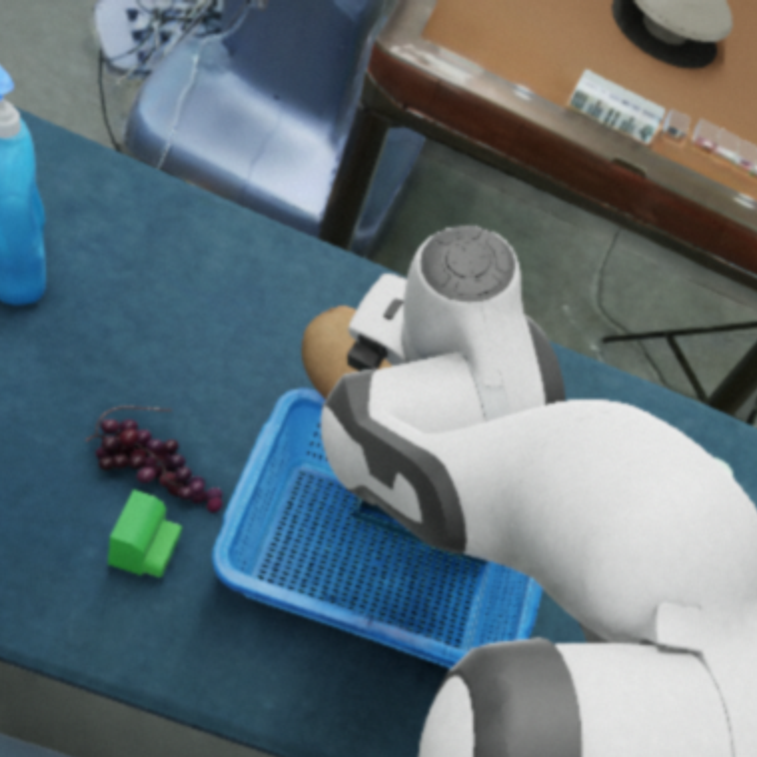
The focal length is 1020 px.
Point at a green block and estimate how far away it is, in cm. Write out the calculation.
Location: (154, 536)
Endpoints: (129, 570), (161, 501)
Size in pixels = √((161 − 129)² + (570 − 501)²) = 76 px
True size ≈ 8.4 cm
Depth = focal length × true size / size in pixels = 1020 × 8.4 / 76 = 112.7 cm
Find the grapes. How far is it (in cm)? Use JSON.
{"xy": [190, 486], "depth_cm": 116.6}
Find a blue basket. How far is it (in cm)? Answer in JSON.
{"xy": [274, 458], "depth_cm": 116.4}
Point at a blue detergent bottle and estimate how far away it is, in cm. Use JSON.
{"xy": [8, 242], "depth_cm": 114.1}
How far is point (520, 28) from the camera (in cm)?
190.4
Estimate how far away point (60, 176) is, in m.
1.359
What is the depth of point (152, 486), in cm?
117.5
